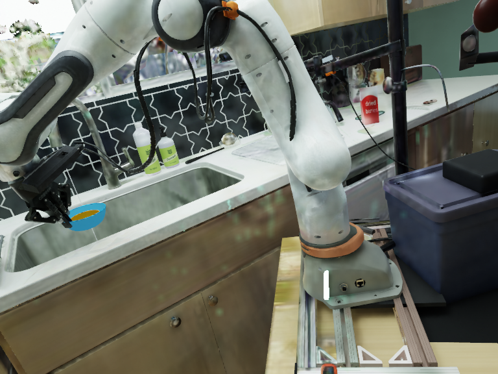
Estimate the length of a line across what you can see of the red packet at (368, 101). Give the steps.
True span ≈ 15.6 cm
Edges: (368, 87), (370, 123)
Span in the image = √((370 − 368)² + (123 − 87)²) = 36 px
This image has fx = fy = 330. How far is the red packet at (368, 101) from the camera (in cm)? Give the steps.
Distance = focal length × true span ÷ span in the image = 330 × 15.6 ÷ 36 = 143.0 cm
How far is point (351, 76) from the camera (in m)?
1.905
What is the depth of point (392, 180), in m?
0.772
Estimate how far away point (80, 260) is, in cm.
79.7
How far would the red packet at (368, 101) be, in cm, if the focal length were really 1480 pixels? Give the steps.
Distance = focal length × true span ÷ span in the image = 1480 × 15.6 ÷ 36 = 641.3 cm
